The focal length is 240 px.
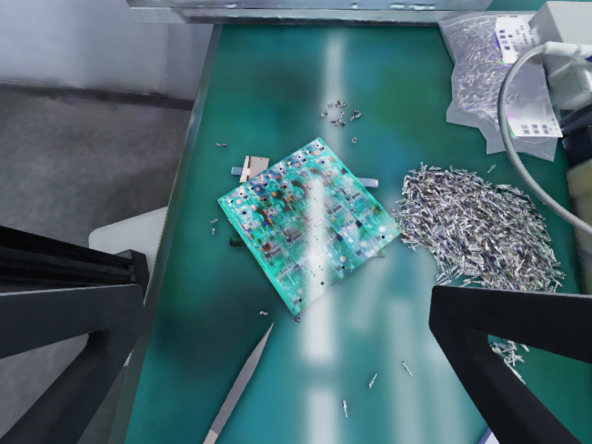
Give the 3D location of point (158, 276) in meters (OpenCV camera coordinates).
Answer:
(-0.145, 0.057, 0.242)

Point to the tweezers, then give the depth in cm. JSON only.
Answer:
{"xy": [227, 405], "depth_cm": 20.7}

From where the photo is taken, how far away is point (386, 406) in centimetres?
21.9

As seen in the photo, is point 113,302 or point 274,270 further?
point 274,270

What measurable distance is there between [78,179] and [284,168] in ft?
4.224

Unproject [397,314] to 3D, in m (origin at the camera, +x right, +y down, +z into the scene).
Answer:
(0.099, 0.092, 0.244)

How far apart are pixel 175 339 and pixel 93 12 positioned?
3.924ft

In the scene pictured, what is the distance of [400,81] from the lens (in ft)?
1.108

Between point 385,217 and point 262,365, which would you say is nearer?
point 262,365

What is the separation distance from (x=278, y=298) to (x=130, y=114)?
142.0cm

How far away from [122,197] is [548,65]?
52.36 inches

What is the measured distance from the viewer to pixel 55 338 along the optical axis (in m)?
0.044

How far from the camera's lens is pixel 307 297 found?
0.781ft

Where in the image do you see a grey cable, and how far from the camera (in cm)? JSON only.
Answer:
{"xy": [535, 188], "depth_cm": 24.8}

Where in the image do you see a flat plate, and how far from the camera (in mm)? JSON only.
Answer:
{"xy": [251, 162], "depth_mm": 283}

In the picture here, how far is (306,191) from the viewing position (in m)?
0.273

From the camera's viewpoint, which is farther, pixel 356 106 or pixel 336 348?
pixel 356 106

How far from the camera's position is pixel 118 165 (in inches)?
43.19

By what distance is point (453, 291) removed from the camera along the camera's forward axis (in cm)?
6.7

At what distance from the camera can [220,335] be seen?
22.8cm

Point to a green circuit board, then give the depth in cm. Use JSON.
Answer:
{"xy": [297, 243], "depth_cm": 25.4}
